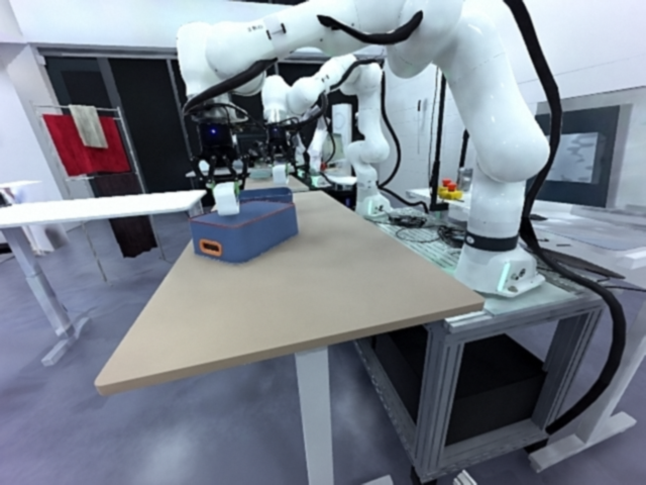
Question: Give the depth of the blue basket at (244,229) relative to the camera. Answer in cm. Roughly is fine.
Answer: 59 centimeters

Question: please estimate depth for the point at (132,462)
Answer in cm. Roughly is fine.
Answer: 100 centimeters

Question: The white digital clock at (224,203) is how far from the camera, in cm? Roughly is fine.
Answer: 60 centimeters

Question: Please estimate how far the white digital clock at (224,203) lies from the blue basket at (244,229). Answer in cm. Roughly is fine.
Answer: 8 centimeters

Question: When you look at this picture and think about how far things are from the camera, which would you say is nearer, the point at (413,270) or the point at (6,461)?
Answer: the point at (413,270)

